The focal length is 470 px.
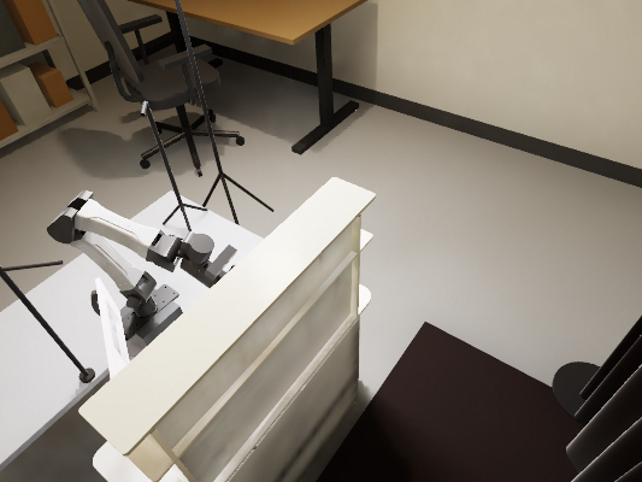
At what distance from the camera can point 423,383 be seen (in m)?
1.766

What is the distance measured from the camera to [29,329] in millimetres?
1503

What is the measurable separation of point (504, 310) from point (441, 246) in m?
0.429

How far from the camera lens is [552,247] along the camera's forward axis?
2.218 m

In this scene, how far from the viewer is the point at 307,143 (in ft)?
9.369

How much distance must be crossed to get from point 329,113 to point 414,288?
135.7 cm

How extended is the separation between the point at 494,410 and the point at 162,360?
4.314 feet

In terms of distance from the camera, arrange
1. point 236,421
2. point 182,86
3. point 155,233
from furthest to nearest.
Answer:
point 182,86
point 155,233
point 236,421

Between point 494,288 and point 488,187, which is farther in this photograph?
point 488,187

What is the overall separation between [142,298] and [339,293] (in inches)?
21.25

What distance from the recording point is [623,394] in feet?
4.090

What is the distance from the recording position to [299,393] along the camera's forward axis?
1.194m

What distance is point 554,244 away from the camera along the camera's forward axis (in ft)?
7.328

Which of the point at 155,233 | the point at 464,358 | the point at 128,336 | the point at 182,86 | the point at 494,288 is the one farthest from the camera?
the point at 182,86

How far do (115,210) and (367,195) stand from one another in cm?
193.2

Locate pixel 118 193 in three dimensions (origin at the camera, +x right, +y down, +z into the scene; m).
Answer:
(-1.158, -0.272, 2.668)

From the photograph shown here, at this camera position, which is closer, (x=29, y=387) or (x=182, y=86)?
(x=29, y=387)

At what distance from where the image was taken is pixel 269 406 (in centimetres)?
113.2

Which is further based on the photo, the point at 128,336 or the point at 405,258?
the point at 405,258

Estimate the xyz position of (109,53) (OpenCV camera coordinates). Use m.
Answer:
(-1.060, -0.936, 2.330)

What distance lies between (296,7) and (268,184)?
974 mm

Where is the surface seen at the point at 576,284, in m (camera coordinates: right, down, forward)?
(1.121, 0.193, 2.060)

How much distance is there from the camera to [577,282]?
2068mm
